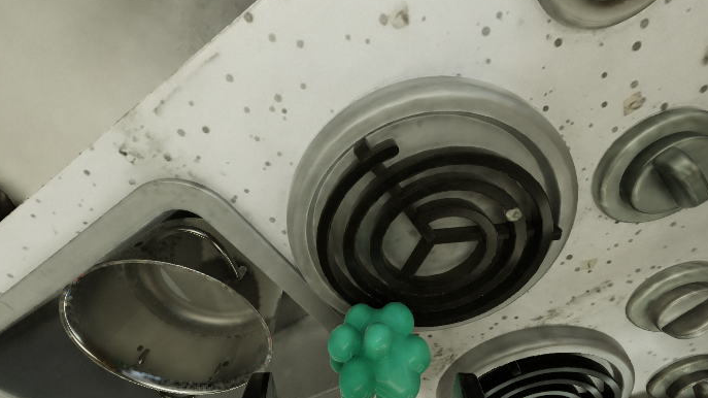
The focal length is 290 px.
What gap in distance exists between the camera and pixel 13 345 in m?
0.222

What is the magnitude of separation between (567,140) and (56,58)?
925 millimetres

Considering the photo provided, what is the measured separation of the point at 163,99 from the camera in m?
0.118

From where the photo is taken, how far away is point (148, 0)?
1.936 feet

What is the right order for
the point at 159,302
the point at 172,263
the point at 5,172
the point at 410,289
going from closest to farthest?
the point at 410,289 → the point at 172,263 → the point at 159,302 → the point at 5,172

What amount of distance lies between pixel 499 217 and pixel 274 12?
0.123m

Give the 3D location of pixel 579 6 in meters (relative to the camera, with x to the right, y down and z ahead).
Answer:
(0.076, -0.064, 0.094)

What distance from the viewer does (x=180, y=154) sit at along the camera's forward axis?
12.8 cm

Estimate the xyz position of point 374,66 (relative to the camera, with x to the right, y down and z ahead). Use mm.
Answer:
(8, -50, 109)

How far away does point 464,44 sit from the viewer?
0.105 m

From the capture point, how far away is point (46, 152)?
2.423 feet

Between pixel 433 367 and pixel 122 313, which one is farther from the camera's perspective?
pixel 122 313

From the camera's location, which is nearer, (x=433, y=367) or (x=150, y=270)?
(x=433, y=367)

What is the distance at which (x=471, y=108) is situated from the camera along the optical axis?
0.338 feet

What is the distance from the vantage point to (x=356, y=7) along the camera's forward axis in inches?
3.99

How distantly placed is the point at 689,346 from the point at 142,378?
15.09 inches

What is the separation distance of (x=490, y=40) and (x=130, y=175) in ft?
0.522

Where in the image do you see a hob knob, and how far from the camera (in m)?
[687, 390], 0.179 m
